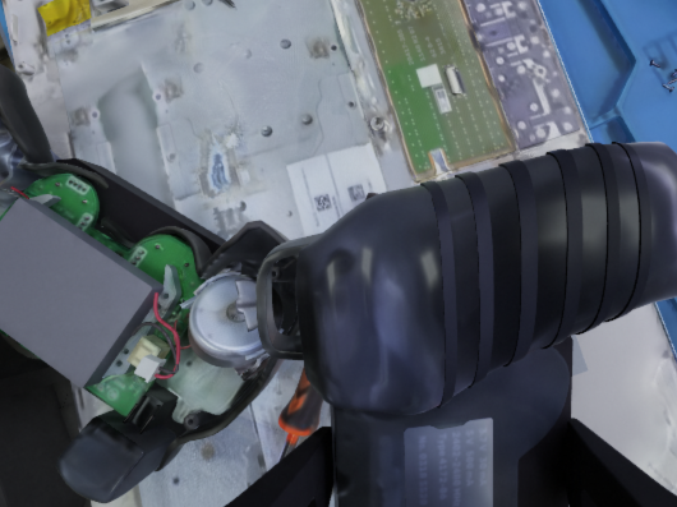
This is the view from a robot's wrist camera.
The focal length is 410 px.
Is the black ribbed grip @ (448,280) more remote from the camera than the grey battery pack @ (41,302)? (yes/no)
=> No.
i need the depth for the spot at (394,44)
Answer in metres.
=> 0.172 meters.
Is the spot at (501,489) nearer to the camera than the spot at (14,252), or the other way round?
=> The spot at (501,489).
